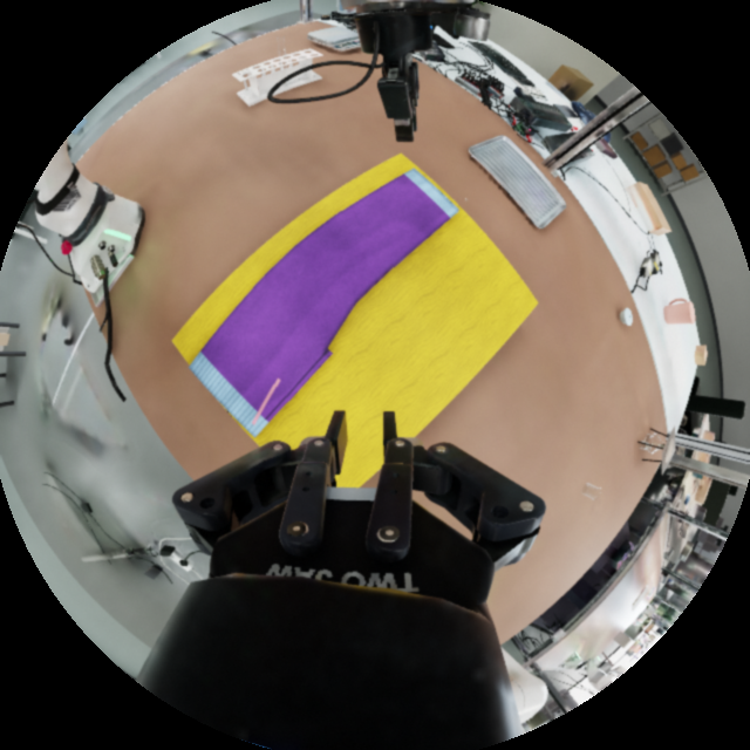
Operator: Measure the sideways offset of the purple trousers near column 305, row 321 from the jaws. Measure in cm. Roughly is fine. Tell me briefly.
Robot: That's 9 cm to the left.
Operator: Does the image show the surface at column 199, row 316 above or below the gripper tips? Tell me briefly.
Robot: The surface at column 199, row 316 appears above the gripper tips in the image.
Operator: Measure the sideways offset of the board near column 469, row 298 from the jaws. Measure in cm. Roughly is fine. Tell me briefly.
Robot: That's 14 cm to the right.
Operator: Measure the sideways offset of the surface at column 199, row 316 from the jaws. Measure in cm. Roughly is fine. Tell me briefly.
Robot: That's 26 cm to the left.
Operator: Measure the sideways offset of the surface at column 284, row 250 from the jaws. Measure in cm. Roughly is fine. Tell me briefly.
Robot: That's 13 cm to the left.
